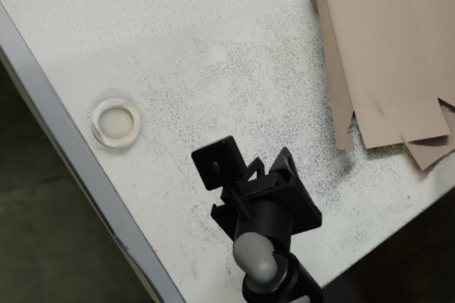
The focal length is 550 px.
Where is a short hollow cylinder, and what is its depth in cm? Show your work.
Position in the image: (115, 120)
Edge pixels: (116, 98), (116, 148)
Apparent size = 148 - 98 = 50 px
Physical size ≈ 6.4 cm
Depth = focal length · physical size / apparent size = 550 · 6.4 / 50 = 70.4 cm
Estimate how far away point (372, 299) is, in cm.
162.4
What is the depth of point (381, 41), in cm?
80.3
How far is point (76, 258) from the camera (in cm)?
149.7
